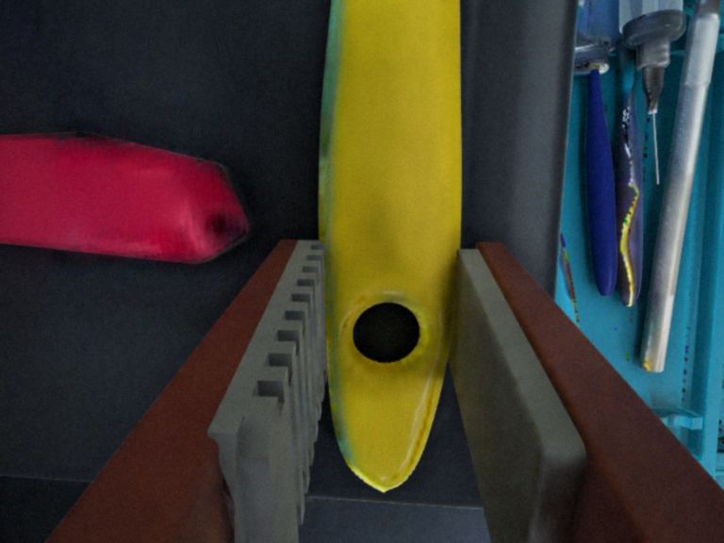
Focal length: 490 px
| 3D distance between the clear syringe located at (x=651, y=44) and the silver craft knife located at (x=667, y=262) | 7.0 cm |
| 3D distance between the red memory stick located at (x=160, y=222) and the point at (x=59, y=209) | 1.4 cm |
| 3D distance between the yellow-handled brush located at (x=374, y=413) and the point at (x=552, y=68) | 5.6 cm |
